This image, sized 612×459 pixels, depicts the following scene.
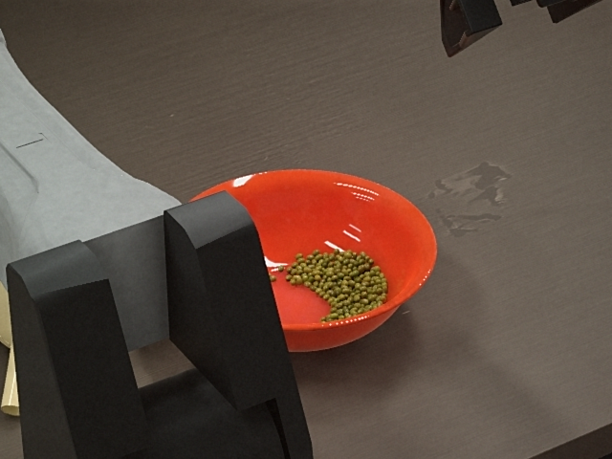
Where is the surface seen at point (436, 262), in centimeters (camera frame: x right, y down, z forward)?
(8.7, 2.2, 163.4)

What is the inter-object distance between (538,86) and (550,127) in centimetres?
5.7

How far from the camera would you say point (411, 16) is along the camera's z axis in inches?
74.95

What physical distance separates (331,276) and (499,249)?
12.7cm

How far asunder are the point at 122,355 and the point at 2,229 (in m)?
0.084

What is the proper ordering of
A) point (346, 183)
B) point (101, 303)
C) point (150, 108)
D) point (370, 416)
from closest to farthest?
point (101, 303)
point (370, 416)
point (346, 183)
point (150, 108)

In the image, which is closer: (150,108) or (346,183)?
(346,183)

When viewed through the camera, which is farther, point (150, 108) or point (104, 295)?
point (150, 108)

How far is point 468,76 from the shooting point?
183.0 cm

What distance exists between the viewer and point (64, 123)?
951 millimetres

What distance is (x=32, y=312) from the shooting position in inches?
33.71

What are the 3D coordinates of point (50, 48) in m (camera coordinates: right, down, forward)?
(-0.195, -0.138, 1.867)

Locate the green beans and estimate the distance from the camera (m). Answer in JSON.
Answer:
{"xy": [378, 277], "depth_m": 1.583}

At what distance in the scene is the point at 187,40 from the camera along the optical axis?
73.82 inches

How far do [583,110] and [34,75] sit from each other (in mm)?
409

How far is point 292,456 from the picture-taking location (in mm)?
903

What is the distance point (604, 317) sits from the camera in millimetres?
1583

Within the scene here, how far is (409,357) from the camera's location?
1550 millimetres
